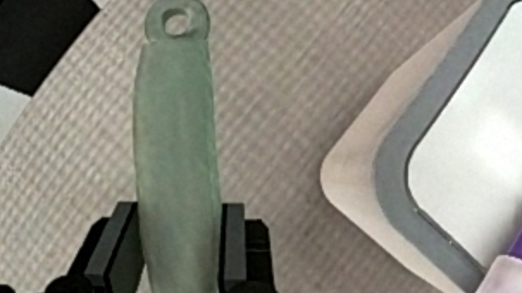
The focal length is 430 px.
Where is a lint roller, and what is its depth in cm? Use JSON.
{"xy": [183, 135], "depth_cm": 12.5}
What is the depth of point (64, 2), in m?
0.41
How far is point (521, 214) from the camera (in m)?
0.15
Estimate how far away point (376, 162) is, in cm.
15.6
